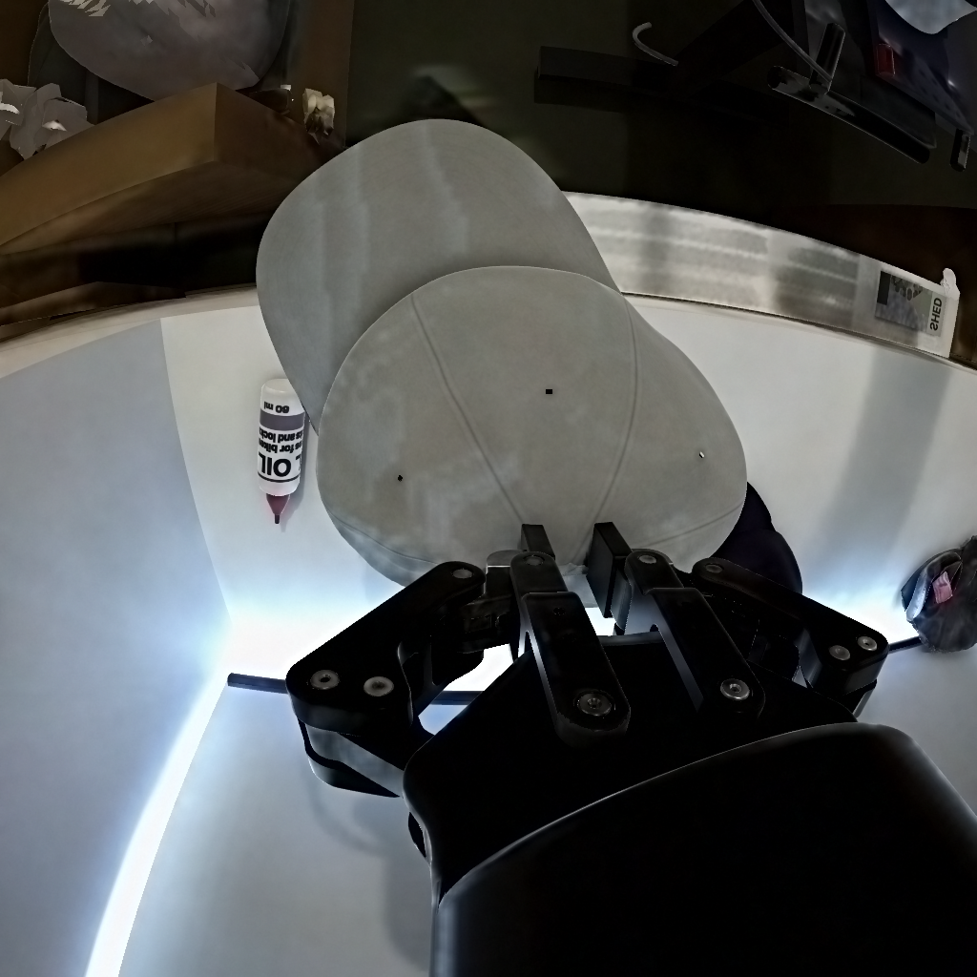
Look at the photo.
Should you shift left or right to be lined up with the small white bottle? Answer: left
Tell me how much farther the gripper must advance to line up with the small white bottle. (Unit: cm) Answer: 23.9
